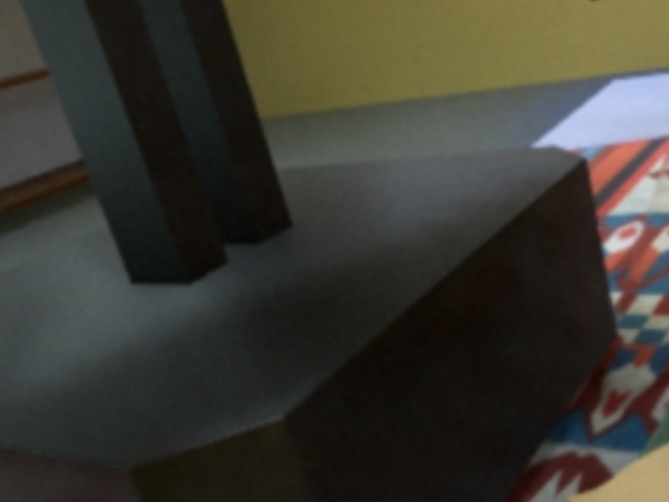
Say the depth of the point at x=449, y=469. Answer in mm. 618
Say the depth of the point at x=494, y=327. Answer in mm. 673
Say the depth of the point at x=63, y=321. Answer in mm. 774
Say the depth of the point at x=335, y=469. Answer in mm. 520
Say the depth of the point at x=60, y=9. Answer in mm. 725
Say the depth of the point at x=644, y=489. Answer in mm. 274
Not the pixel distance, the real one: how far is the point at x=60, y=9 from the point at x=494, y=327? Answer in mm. 439
